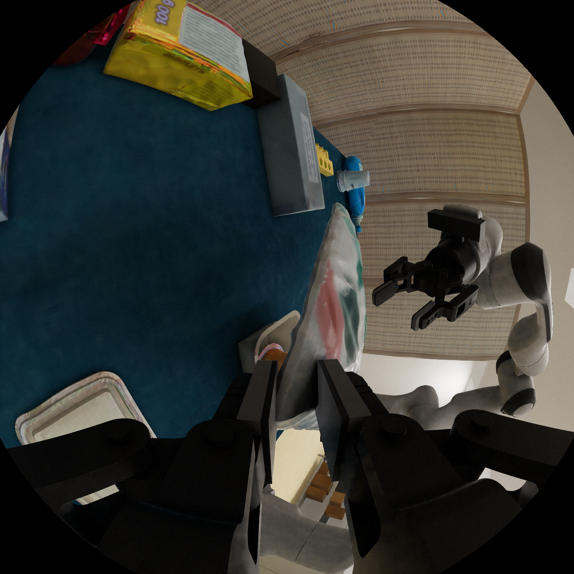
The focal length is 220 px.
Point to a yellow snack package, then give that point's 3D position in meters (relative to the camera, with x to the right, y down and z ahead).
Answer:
[212,51], at (-0.073, -0.229, 0.121)

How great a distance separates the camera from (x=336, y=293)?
0.320 ft

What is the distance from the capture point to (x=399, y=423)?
31 mm

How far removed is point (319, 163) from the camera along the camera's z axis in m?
0.467

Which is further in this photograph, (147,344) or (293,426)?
(147,344)

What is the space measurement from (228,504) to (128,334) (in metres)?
0.193

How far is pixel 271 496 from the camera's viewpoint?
12.98 inches

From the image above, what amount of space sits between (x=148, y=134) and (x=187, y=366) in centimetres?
24.4

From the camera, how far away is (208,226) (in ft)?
0.777

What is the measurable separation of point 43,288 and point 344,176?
2.443 ft

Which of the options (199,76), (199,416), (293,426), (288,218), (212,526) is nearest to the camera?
(212,526)

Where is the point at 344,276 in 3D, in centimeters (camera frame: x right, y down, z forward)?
(2.9, -0.5, 10.9)

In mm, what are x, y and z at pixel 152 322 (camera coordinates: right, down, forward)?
(-126, 33, 181)

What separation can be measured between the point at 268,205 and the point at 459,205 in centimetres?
30.1

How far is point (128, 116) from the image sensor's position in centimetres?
12.6

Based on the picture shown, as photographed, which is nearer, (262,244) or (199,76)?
(199,76)

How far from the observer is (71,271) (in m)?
0.112

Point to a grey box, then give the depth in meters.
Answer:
(283, 148), 0.295 meters

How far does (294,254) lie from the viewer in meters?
0.423
